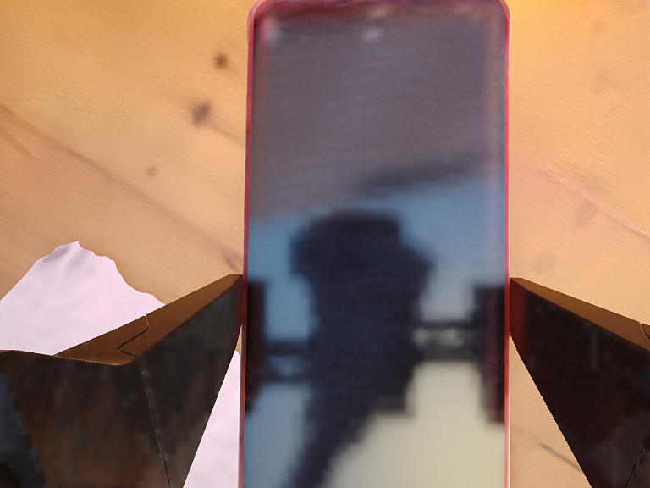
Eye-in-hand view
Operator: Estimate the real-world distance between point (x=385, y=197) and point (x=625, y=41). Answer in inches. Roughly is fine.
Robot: Best guess: 7 in.
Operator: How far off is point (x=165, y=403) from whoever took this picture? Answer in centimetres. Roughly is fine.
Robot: 7 cm from the camera.
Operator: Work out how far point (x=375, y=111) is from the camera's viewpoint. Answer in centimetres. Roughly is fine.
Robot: Point (x=375, y=111) sits about 11 cm away.
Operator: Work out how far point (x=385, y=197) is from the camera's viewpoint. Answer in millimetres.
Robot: It's about 107 mm away.
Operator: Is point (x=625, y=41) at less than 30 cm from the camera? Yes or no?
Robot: Yes.
